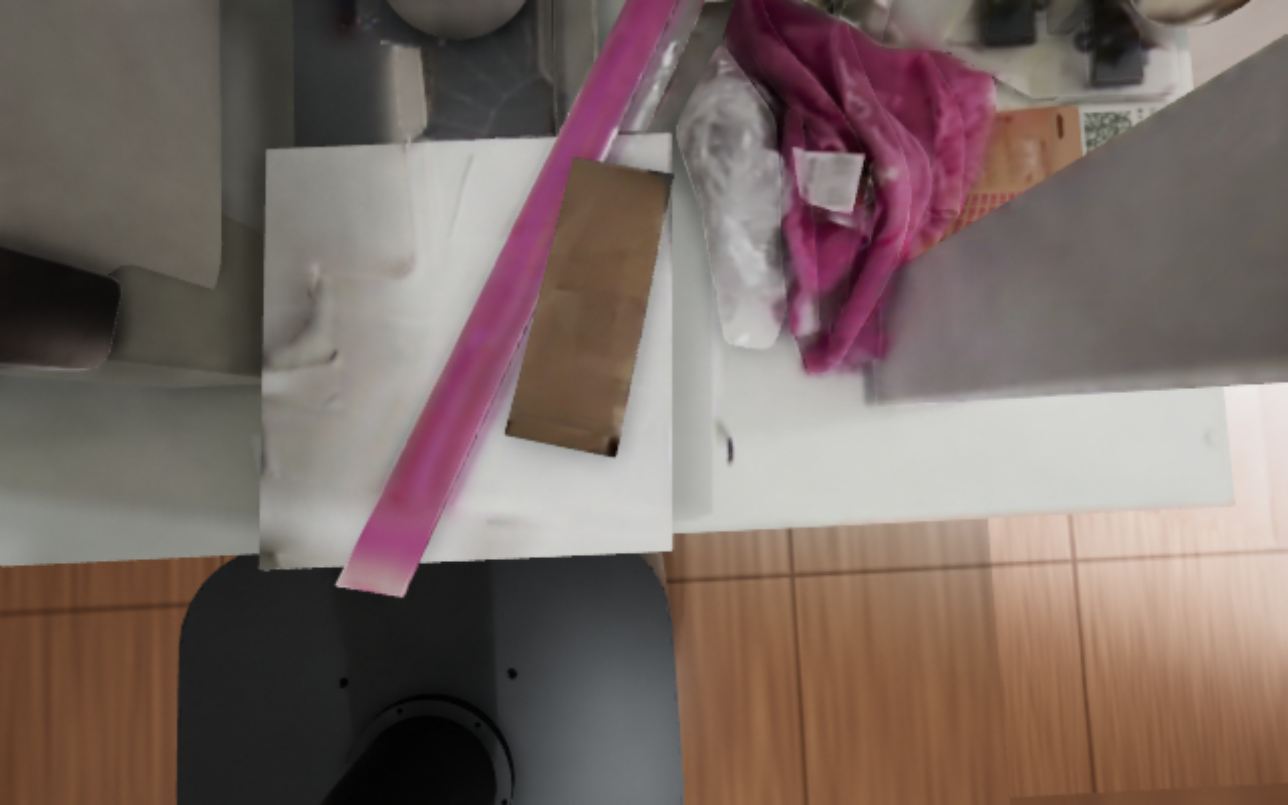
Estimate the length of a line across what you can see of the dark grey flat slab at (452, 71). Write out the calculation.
Real size ≈ 13.2 cm
Endpoints: (293, 74), (555, 70)
Apparent size = sqrt((555 - 293)^2 + (74 - 70)^2) = 262 px
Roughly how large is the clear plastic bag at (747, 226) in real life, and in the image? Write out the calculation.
Real size ≈ 15.8 cm
Endpoints: (710, 60), (774, 340)
Apparent size = sqrt((774 - 710)^2 + (340 - 60)^2) = 287 px
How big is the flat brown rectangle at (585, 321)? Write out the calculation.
Real size ≈ 13.7 cm
Endpoints: (560, 446), (618, 165)
Apparent size = sqrt((618 - 560)^2 + (446 - 165)^2) = 287 px
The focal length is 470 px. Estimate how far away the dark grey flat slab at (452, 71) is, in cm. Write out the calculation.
Depth = focal length * real size / apparent size = 470 * 13.2 / 262 = 23.7 cm
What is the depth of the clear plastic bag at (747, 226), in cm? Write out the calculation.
Depth = focal length * real size / apparent size = 470 * 15.8 / 287 = 25.9 cm
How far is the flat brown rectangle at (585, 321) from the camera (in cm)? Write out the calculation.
Depth = focal length * real size / apparent size = 470 * 13.7 / 287 = 22.4 cm
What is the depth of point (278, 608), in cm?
54.7
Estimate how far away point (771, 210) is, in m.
0.263
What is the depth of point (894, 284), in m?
0.257
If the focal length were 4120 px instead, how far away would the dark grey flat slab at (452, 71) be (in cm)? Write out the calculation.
Depth = focal length * real size / apparent size = 4120 * 13.2 / 262 = 207.6 cm
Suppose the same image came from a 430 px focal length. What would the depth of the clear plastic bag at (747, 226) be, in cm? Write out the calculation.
Depth = focal length * real size / apparent size = 430 * 15.8 / 287 = 23.7 cm
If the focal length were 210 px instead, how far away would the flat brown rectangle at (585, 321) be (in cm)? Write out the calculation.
Depth = focal length * real size / apparent size = 210 * 13.7 / 287 = 10.0 cm
